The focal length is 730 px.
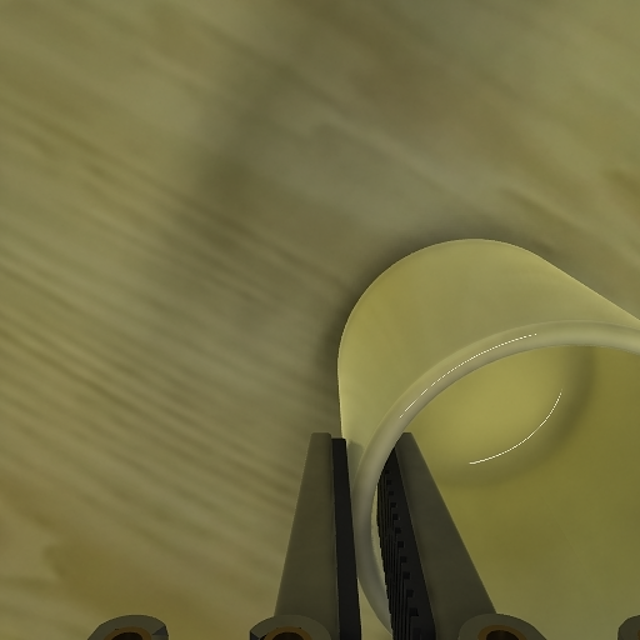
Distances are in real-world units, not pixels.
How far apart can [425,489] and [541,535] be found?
78 mm

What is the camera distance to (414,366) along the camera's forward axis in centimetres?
13.9

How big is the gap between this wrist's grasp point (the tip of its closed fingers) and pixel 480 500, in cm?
7.4

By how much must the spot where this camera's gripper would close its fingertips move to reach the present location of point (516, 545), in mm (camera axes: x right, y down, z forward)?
(43, 24, 36)

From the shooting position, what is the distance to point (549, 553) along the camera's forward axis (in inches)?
7.41

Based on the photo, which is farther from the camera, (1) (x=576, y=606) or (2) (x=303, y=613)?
(1) (x=576, y=606)

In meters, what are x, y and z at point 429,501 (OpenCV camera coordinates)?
(0.019, 0.032, 0.130)

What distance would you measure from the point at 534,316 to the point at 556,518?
8.8 cm

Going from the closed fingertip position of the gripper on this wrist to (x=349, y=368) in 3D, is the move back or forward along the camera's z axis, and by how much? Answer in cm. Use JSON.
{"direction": "forward", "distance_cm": 2.9}

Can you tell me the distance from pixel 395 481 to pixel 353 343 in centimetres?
6.4

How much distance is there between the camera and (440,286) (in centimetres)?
17.3

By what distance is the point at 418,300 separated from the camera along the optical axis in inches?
6.79

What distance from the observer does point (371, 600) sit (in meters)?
0.143

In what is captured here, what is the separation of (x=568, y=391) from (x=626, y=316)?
8.9cm

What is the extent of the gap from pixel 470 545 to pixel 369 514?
0.226ft

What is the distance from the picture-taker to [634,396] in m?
0.188

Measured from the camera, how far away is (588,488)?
0.200m

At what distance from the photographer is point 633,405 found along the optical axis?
0.622 feet

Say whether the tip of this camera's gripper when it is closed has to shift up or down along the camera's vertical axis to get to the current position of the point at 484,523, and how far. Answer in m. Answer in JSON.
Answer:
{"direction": "down", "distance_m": 0.022}

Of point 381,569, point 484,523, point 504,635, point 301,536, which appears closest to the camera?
point 504,635

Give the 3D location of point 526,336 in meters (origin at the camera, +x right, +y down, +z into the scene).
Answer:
(0.036, 0.003, 0.129)

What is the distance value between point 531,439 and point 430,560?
0.419 feet

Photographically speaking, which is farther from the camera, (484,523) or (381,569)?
(484,523)

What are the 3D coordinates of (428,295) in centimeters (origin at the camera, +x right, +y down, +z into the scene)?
(2.5, -0.6, 17.1)

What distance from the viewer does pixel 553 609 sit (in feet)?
0.555

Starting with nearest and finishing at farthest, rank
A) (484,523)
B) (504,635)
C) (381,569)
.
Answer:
(504,635) < (381,569) < (484,523)

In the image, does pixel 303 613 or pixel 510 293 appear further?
pixel 510 293
